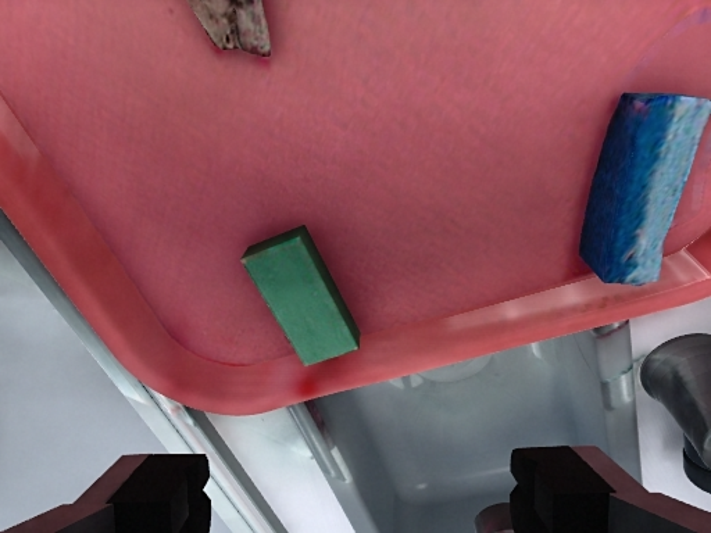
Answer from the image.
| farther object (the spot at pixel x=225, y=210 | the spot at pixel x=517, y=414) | the spot at pixel x=517, y=414 |
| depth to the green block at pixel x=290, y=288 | 19 centimetres |
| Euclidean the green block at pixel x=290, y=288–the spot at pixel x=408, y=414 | 18 centimetres |
